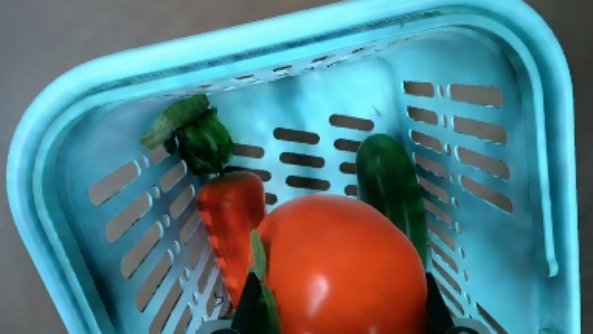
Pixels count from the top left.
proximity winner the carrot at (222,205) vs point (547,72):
Point (547,72)
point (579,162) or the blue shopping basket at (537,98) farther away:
Point (579,162)
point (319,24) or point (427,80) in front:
Point (319,24)
